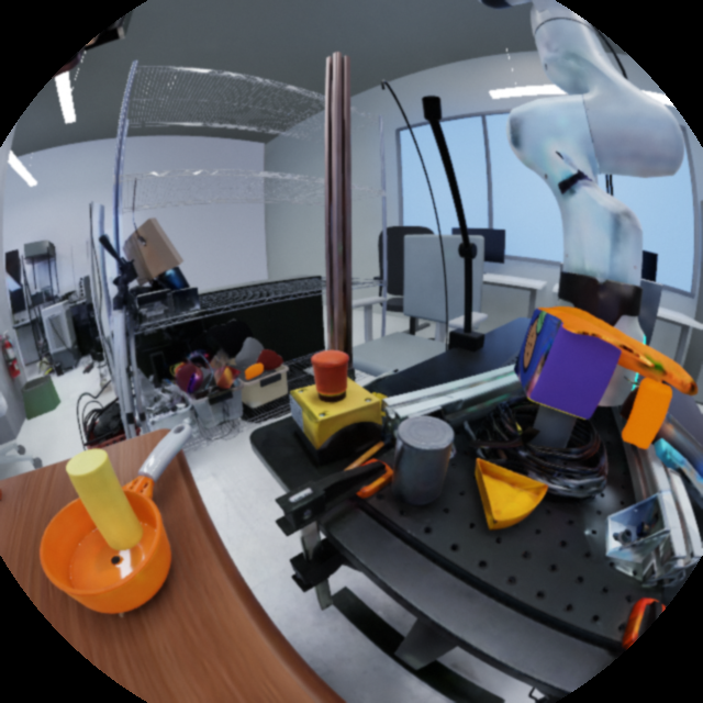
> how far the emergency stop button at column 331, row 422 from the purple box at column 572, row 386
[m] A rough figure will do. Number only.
0.22
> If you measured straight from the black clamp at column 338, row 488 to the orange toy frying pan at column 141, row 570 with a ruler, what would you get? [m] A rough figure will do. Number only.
0.15
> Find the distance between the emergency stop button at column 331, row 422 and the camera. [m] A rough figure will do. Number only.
0.25
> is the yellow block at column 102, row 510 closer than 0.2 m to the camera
yes
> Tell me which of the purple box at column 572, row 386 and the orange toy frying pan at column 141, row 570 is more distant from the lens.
purple box
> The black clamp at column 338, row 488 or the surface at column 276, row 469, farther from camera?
surface at column 276, row 469
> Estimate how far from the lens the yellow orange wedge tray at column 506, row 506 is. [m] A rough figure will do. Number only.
0.18
